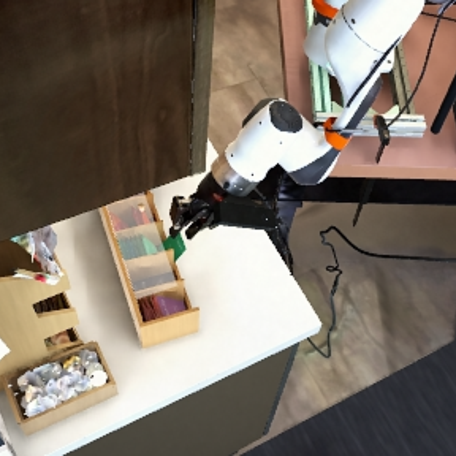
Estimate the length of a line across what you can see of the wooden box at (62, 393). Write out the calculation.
True span ≈ 11.0 cm
Endpoints: (49, 357), (71, 416)
Span in pixels = √((71 − 49)² + (416 − 357)²) = 63 px
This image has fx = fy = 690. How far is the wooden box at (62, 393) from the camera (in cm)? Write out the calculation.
Distance from the camera = focal length × true span / span in pixels = 690 × 11.0 / 63 = 120.5 cm
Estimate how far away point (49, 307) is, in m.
1.173
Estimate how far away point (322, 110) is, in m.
1.589
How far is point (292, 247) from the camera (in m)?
2.500
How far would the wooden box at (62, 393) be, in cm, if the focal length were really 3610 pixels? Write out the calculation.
Distance from the camera = focal length × true span / span in pixels = 3610 × 11.0 / 63 = 630.3 cm
